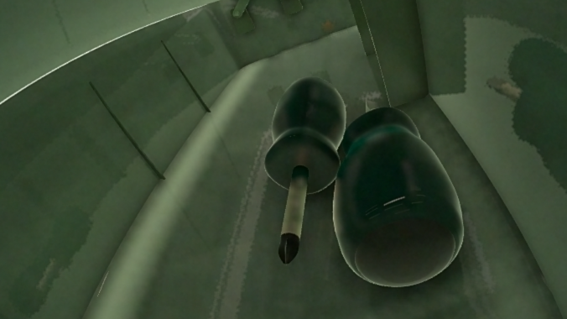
Planning a pinch grasp on the dark green stubby screwdriver at x=384, y=161: how wide is it?
Answer:
Close to 28 mm.
